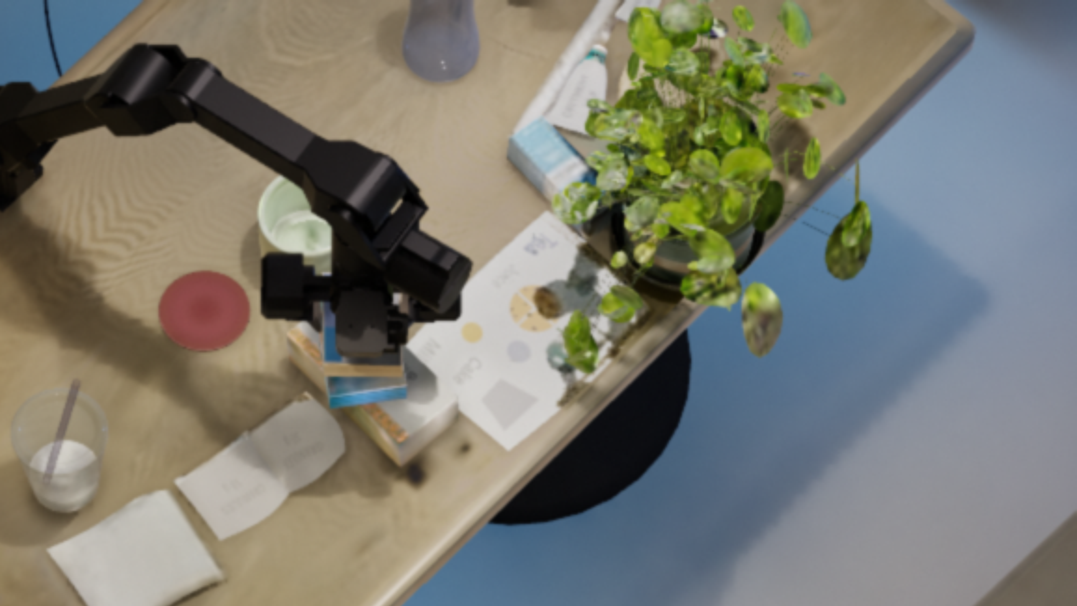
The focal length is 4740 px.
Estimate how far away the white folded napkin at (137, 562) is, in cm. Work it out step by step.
Real size ≈ 13.0 cm
Endpoints: (80, 596), (197, 529)
Apparent size = √((197 - 80)² + (596 - 529)²) = 135 px
Distance from the camera = focal length · real size / apparent size = 4740 · 13.0 / 135 = 456.4 cm
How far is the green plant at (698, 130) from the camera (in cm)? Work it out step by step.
Real size ≈ 25.0 cm
Endpoints: (625, 266), (747, 39)
Apparent size = √((747 - 625)² + (266 - 39)²) = 258 px
Distance from the camera = focal length · real size / apparent size = 4740 · 25.0 / 258 = 459.3 cm
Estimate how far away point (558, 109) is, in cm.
473.4
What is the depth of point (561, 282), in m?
4.64
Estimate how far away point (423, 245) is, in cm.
428.6
